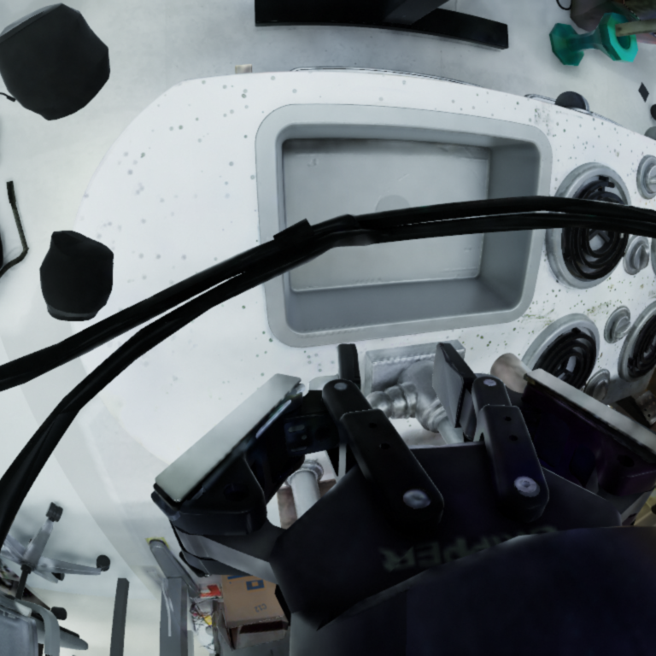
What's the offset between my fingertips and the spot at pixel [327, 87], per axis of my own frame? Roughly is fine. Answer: The displacement from the fingertips to the spot at pixel [327, 87] in the end-effector frame is 3 cm left, 15 cm up and 11 cm forward.
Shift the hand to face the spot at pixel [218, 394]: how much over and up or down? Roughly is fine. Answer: Pointing the fingers straight at the spot at pixel [218, 394] calls for a shift of 13 cm left and 9 cm down.
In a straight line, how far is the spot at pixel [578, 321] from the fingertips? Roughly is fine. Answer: The distance from the fingertips to the spot at pixel [578, 321] is 31 cm.
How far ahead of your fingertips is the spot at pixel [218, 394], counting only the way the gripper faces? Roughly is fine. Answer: The remaining forward travel before the fingers are even with the spot at pixel [218, 394] is 12 cm.
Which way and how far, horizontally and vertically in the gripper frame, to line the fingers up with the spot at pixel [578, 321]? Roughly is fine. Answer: The alignment correction needed for the spot at pixel [578, 321] in the tool frame is 24 cm right and 4 cm down.
